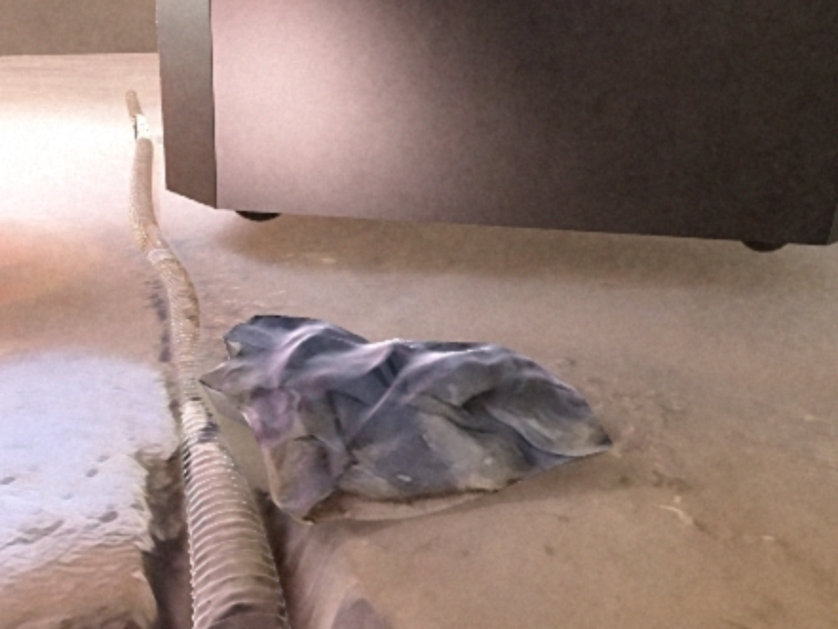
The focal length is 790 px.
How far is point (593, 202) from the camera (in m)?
0.618
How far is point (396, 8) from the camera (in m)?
0.577
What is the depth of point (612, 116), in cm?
59.4
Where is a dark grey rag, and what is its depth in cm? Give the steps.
Location: (329, 432)
Edge pixels: (214, 409), (590, 461)
Apparent span = sqrt((590 - 214)**2 + (461 - 409)**2) = 380 px
True span ~ 18.4 cm
Distance from the camera = focal length * true span / apparent span = 790 * 18.4 / 380 = 38.3 cm
